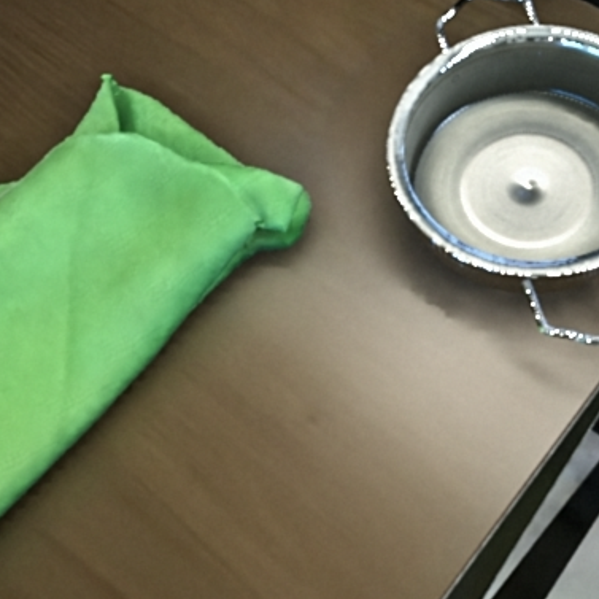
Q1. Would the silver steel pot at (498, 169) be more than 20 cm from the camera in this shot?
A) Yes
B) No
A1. A) Yes

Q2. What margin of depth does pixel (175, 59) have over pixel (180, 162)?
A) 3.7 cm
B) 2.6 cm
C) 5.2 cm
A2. C) 5.2 cm

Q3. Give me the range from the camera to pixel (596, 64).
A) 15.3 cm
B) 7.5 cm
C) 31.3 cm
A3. C) 31.3 cm

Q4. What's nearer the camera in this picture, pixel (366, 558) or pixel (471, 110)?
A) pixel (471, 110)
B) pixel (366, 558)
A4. B) pixel (366, 558)

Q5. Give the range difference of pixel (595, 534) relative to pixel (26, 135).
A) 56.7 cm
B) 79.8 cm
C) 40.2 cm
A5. A) 56.7 cm

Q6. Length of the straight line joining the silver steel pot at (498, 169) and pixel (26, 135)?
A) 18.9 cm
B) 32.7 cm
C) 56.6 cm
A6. A) 18.9 cm

